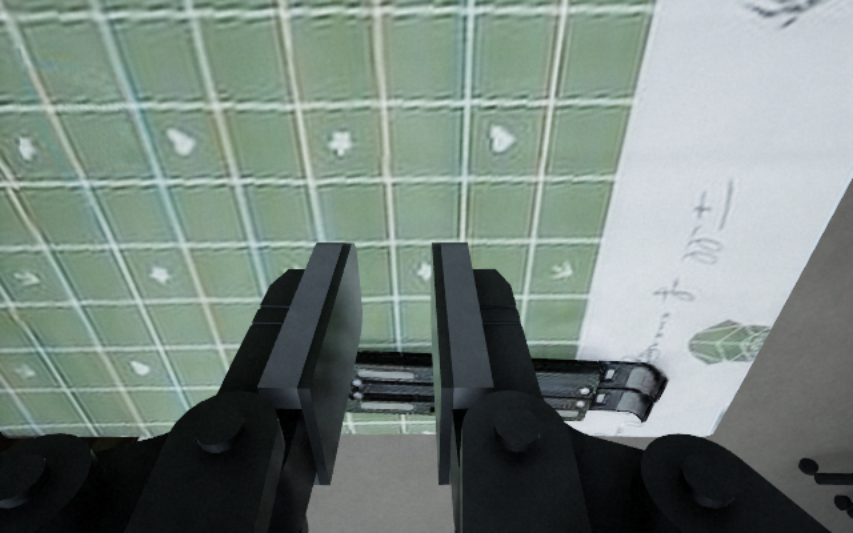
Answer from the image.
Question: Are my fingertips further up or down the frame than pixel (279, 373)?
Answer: Up.

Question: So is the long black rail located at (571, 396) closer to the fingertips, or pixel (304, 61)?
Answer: Pixel (304, 61).

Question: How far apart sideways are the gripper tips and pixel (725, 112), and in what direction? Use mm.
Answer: 186 mm right.

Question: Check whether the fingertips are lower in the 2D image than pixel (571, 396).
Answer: No.

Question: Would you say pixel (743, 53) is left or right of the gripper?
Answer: Right.

